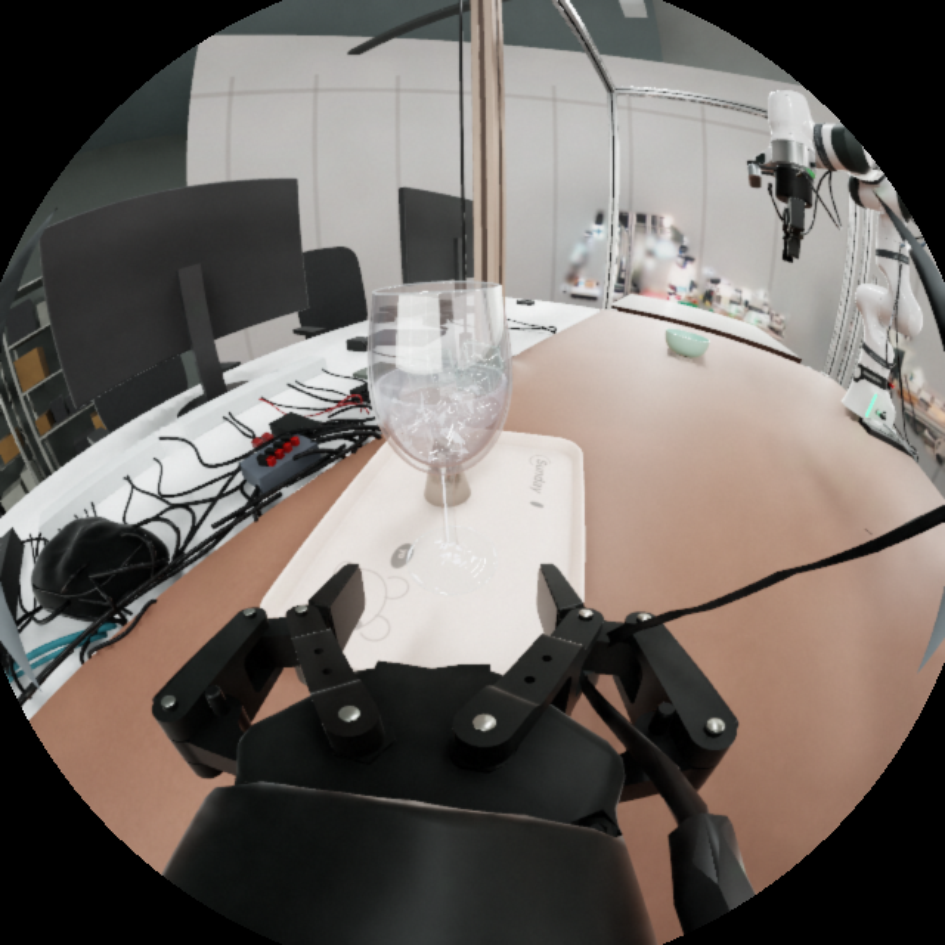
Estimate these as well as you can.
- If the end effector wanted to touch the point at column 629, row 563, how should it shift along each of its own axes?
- right by 14.0 centimetres, then down by 4.4 centimetres, then forward by 10.0 centimetres
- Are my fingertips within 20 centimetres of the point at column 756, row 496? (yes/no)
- no
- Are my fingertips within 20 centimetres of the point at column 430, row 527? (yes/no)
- yes
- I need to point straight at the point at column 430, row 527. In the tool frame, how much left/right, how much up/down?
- left by 2.6 centimetres, then down by 2.3 centimetres
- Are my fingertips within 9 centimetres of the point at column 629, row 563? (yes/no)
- no
